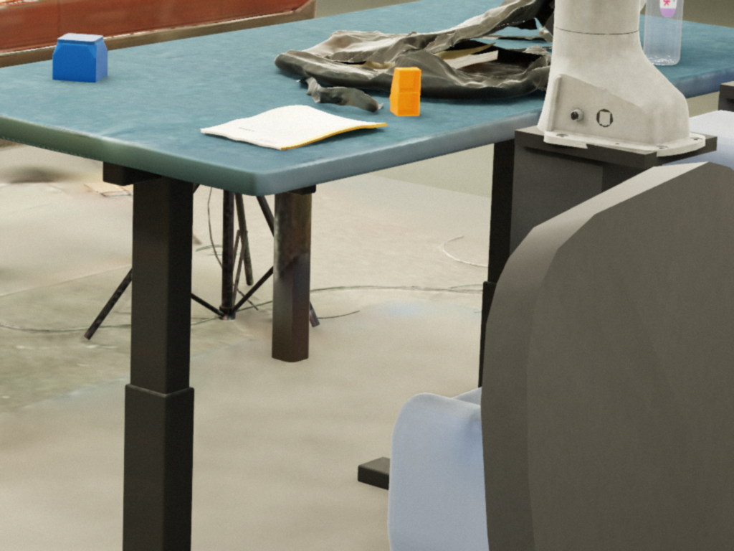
Say the depth of the small blue box at (x=71, y=65). In m, please. Tell me briefly.
Around 3.95 metres.

Check whether the white booklet at (x=289, y=121) lies at a greater depth than the point at (x=357, y=458). Return a boolean.
false

In this image, which is closer: the point at (x=265, y=383) or the orange toy block at (x=408, y=90)? Tell me briefly.
I'd say the orange toy block at (x=408, y=90).

Compute the depth of the point at (x=38, y=11) in camera coordinates. In m, please. Tell me briefly.
The depth is 4.74 metres.

Judge whether the point at (x=202, y=475) lies more than 4 metres away from the camera. Return a boolean.
true

Find the distance between the point at (x=325, y=338) and the camera. In m, please. Tell me briefly.
Roughly 5.61 metres.

How far into the scene is the point at (x=393, y=48), counting from the camera? In m, please. Tell me briefly.
It's roughly 4.00 metres from the lens.

